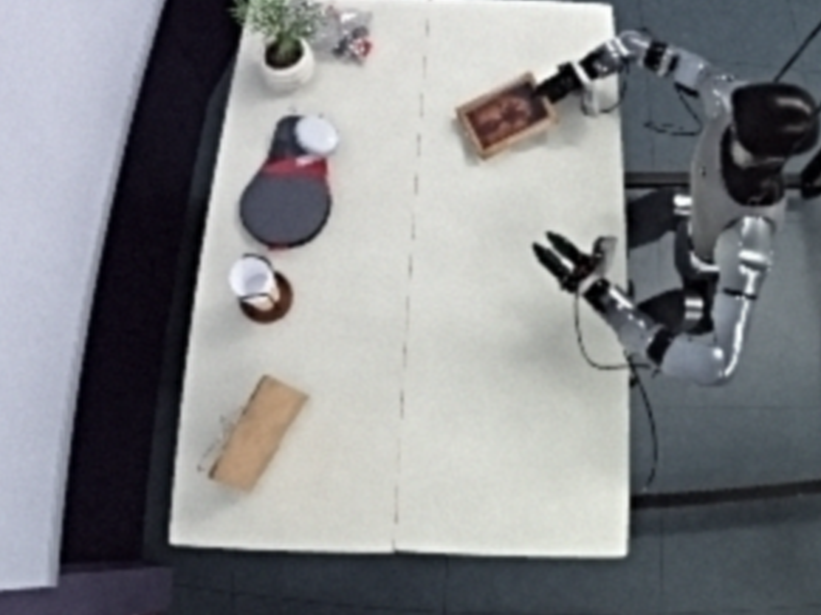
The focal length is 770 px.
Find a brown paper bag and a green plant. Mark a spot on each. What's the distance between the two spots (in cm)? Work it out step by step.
Brown paper bag: at (263, 435), depth ≈ 127.3 cm
Green plant: at (283, 63), depth ≈ 151.8 cm
Gap in the image plane ≈ 71.1 cm
Depth gap = 151.8 − 127.3 = 24.5 cm
Total distance = √(gap in the image plane² + depth gap²) = √(71.1² + 24.5²) = 75.2 cm
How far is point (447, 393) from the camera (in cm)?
135.4
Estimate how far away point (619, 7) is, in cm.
259.0
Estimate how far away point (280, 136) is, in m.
1.506
